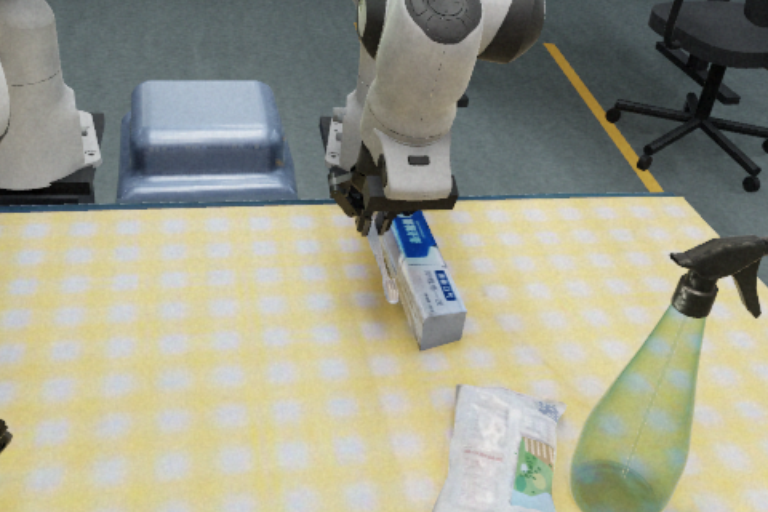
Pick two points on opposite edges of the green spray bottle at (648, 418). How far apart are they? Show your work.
Actual span ≈ 8.2 cm
Edge pixels: (598, 399), (691, 436)
Span in pixels = √((691 − 598)² + (436 − 399)²) = 100 px
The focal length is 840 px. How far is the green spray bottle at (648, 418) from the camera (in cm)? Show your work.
Distance from the camera = focal length × actual span / span in pixels = 840 × 8.2 / 100 = 68.9 cm
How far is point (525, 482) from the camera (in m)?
0.771
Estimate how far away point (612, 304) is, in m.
1.053
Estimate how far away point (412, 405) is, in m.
0.873
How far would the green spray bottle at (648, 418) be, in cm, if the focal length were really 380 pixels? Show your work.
Distance from the camera = focal length × actual span / span in pixels = 380 × 8.2 / 100 = 31.2 cm
